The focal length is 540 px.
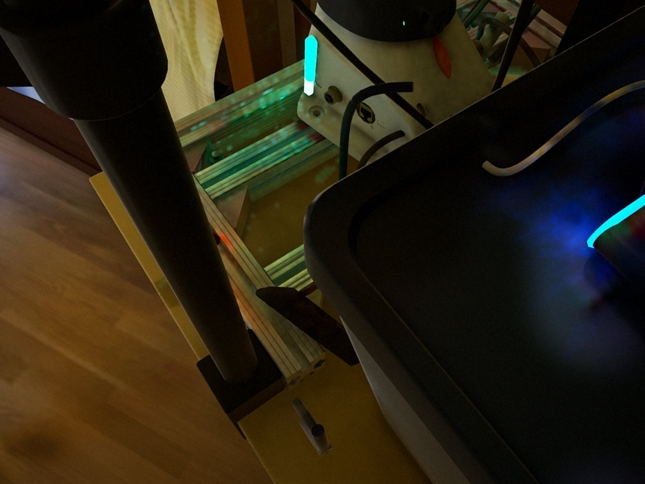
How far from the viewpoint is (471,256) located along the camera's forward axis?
10.02 inches

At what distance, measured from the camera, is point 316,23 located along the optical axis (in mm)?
344

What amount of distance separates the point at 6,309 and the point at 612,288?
1471mm

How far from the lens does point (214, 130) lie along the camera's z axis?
561 mm

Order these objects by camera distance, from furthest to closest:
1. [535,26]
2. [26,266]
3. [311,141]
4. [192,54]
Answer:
1. [26,266]
2. [192,54]
3. [535,26]
4. [311,141]

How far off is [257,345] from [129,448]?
36.59 inches

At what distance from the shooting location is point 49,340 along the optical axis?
4.369 feet

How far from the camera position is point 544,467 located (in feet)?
0.680

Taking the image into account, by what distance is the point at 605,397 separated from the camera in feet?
0.724

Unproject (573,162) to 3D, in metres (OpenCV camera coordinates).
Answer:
(0.131, -0.041, 0.283)

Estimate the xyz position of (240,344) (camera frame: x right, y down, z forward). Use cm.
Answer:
(-5.4, 6.7, 35.8)

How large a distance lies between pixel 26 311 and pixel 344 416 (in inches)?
47.10

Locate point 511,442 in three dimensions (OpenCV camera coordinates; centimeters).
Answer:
(7.4, 7.9, 21.2)

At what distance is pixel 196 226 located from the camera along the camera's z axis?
0.763ft

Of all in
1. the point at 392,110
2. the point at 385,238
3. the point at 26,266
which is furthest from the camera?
the point at 26,266

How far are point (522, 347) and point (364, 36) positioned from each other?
318 mm

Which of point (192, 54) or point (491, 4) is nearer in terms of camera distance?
point (491, 4)

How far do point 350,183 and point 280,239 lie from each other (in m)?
0.275

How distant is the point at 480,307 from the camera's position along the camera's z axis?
241mm

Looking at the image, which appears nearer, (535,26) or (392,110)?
(392,110)

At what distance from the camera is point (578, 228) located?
262mm

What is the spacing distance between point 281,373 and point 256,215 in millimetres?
184

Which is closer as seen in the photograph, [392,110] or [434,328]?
[434,328]
